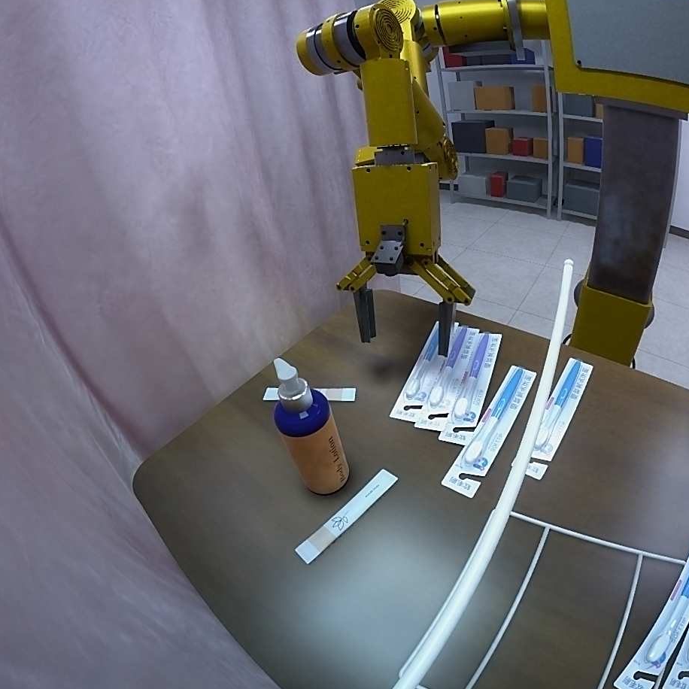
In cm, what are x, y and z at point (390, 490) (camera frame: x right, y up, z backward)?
(5.2, -16.9, -38.6)

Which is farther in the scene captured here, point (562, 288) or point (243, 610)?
point (243, 610)

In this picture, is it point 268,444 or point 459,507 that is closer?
point 459,507

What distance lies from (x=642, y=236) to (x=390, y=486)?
603 millimetres

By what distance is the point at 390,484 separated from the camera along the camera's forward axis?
38.9cm

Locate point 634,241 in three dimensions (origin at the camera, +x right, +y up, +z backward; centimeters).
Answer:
(52.9, 18.1, -47.7)

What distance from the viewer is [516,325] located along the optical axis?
1678 millimetres

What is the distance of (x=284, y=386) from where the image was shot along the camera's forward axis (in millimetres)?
310

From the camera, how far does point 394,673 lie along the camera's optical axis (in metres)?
0.224

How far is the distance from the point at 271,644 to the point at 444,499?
0.245 m

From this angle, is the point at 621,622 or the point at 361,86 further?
the point at 361,86

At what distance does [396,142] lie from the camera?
300 millimetres

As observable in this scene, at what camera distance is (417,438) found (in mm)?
435

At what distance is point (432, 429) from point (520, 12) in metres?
0.714

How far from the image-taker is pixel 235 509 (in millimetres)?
395

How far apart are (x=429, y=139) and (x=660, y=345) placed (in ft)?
5.825

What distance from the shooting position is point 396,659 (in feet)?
0.771
